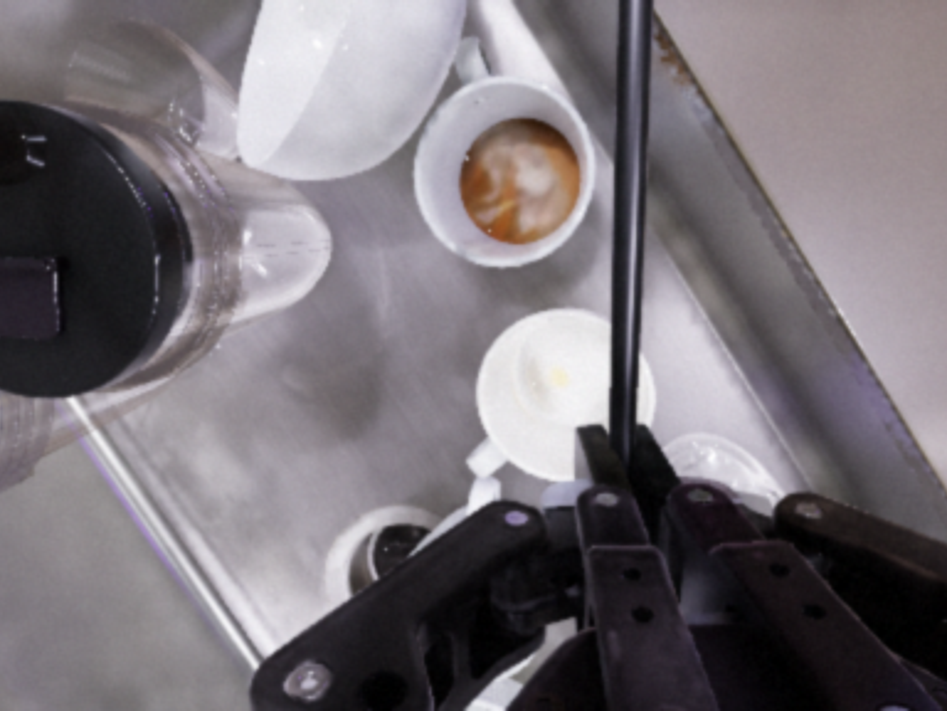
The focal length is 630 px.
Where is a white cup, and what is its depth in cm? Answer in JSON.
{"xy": [514, 169], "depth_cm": 35.7}
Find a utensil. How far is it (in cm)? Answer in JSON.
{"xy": [627, 146], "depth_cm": 13.3}
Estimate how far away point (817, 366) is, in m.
0.273
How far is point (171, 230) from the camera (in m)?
0.204
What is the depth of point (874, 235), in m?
0.182
